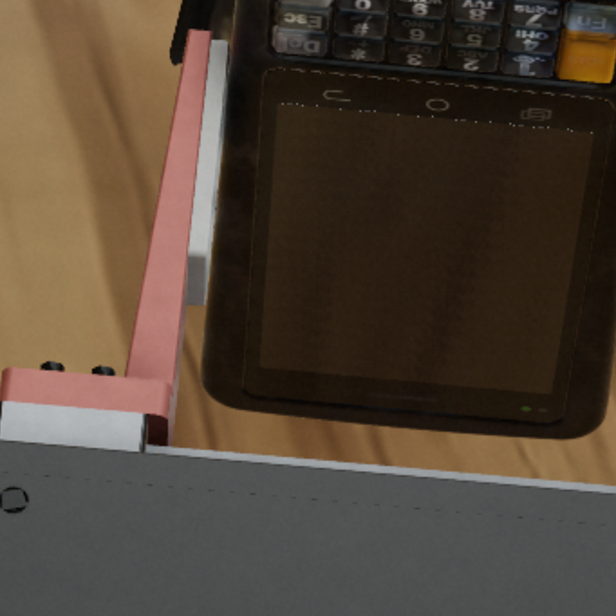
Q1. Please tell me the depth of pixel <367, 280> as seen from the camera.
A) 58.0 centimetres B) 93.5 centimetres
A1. B

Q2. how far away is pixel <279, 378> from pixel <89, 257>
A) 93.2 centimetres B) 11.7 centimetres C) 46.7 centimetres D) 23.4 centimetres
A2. C

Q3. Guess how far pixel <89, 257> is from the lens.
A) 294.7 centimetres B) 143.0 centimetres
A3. B

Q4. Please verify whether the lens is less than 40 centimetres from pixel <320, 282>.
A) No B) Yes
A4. A

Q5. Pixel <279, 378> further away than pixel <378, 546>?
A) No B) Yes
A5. B

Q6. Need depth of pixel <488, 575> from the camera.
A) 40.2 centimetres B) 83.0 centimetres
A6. B

